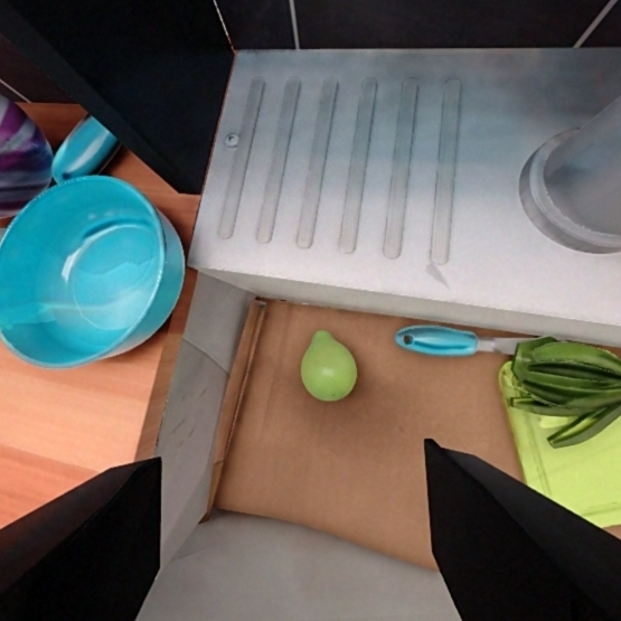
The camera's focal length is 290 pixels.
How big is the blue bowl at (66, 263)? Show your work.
Actual span ≈ 7.3 cm
Edge pixels: (8, 350), (153, 206)
Span in the image = sqrt((153 - 8)^2 + (350 - 206)^2) = 204 px
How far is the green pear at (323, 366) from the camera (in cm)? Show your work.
Actual span ≈ 3.7 cm
Edge pixels: (306, 351), (350, 390)
Span in the image = sqrt((350 - 306)^2 + (390 - 351)^2) = 59 px
Depth = focal length * actual span / span in the image = 290 * 3.7 / 59 = 18.2 cm
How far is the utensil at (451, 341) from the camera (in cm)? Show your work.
Actual span ≈ 7.5 cm
Edge pixels: (395, 337), (515, 347)
Span in the image = sqrt((515 - 395)^2 + (347 - 337)^2) = 120 px
Depth = focal length * actual span / span in the image = 290 * 7.5 / 120 = 18.1 cm
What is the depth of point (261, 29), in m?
0.138
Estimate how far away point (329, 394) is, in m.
0.181
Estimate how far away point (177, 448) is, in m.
0.144
